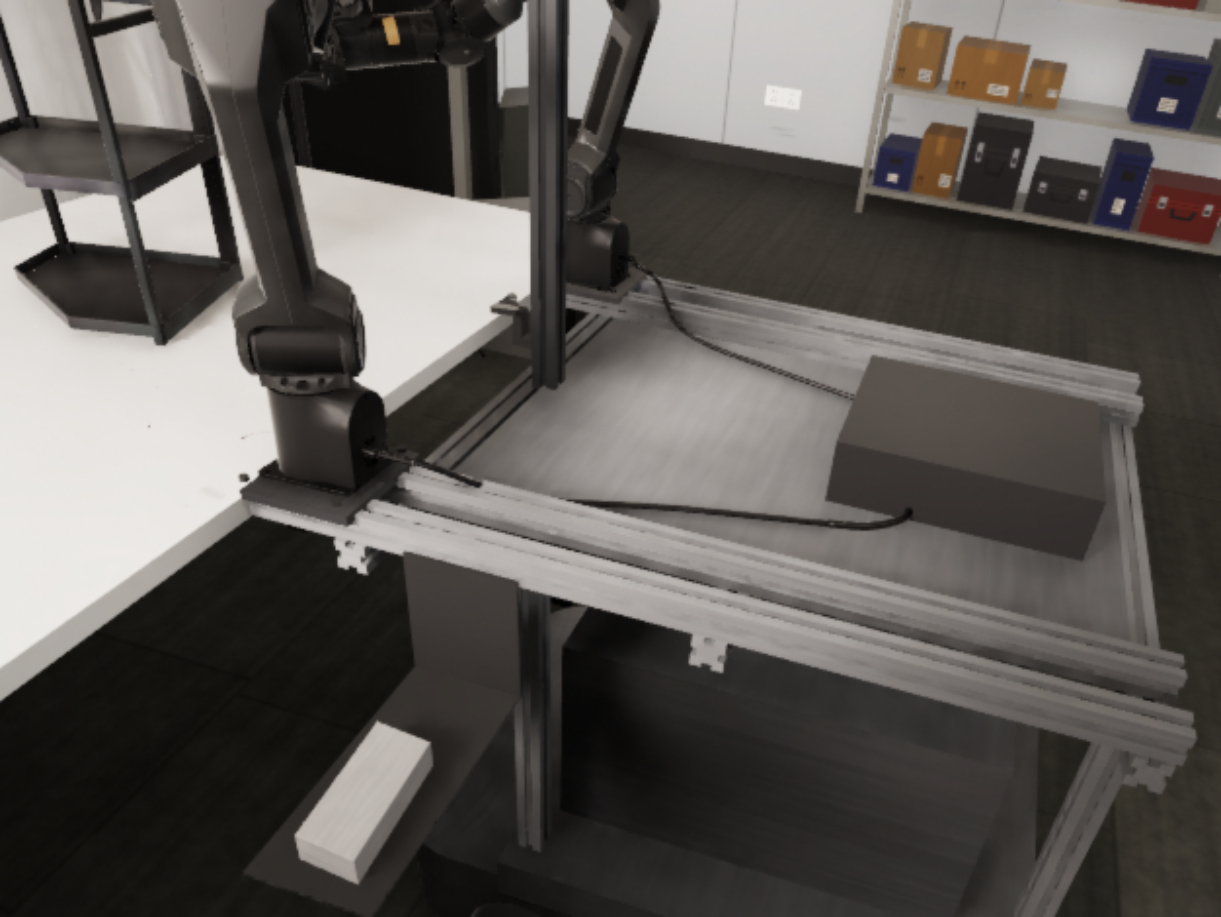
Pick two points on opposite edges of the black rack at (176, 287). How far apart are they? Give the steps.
Actual size ≈ 23.1 cm
Opposite edges: (21, 182), (218, 145)
Size in the image = sqrt((218 - 21)^2 + (182 - 145)^2) = 200 px
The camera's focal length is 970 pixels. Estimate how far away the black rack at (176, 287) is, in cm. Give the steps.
Distance = focal length * actual size / size in the image = 970 * 23.1 / 200 = 112.0 cm
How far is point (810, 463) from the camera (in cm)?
106.9
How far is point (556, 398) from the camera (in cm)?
113.6
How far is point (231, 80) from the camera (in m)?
0.64
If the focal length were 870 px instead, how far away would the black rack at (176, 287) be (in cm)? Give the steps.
Distance = focal length * actual size / size in the image = 870 * 23.1 / 200 = 100.5 cm
